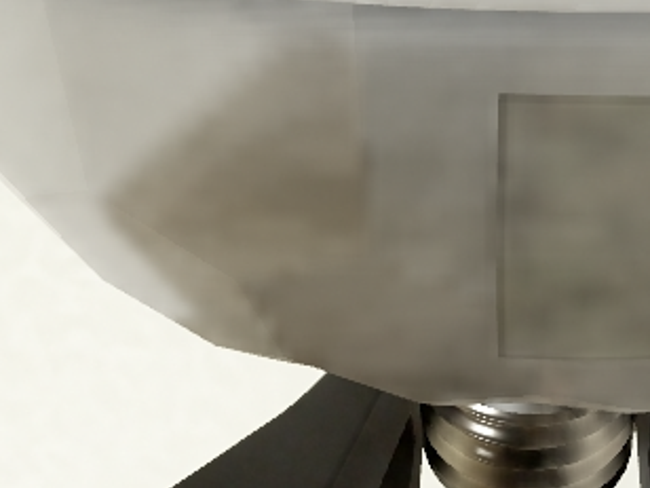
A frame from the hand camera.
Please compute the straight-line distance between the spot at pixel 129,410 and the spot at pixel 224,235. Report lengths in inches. 7.5 in
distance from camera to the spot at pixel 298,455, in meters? Approximately 0.074 m.
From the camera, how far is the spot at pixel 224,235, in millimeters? Maybe 40 mm.
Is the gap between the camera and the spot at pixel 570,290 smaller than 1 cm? nope
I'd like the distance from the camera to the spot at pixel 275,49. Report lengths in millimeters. Approximately 33 mm.
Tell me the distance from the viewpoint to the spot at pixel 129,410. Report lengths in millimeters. Estimated at 222 mm.
